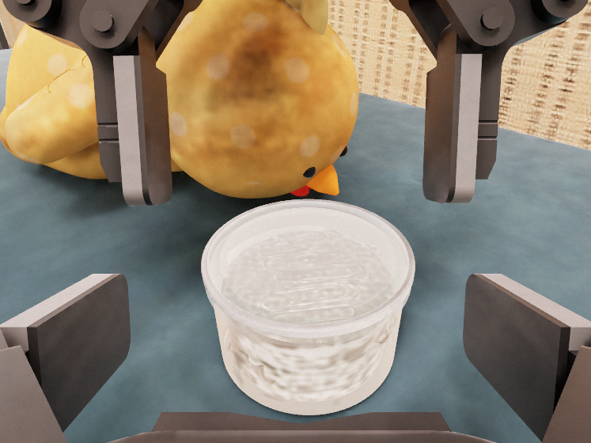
Prompt: Farther one, the surface at (105, 169) or the surface at (253, 63)?
(A) the surface at (253, 63)
(B) the surface at (105, 169)
Response: A

Prompt: Could you tell me how far apart the surface at (253, 63) and the surface at (105, 169) really are?
(A) 0.072 m
(B) 0.040 m
(C) 0.231 m
(D) 0.129 m
Response: A

Prompt: 0.7 m — is the surface at (381, 123) closer than that to the camera?
(A) Yes
(B) No
Response: A

Prompt: Please tell me the depth of the surface at (160, 330) as seen from the camera.
(A) 0.087 m
(B) 0.145 m
(C) 0.052 m
Response: B

Prompt: How far would I have to move to get from the surface at (160, 330) to the surface at (404, 370) in a straight line?
(A) 0.318 m
(B) 0.162 m
(C) 0.082 m
Response: C

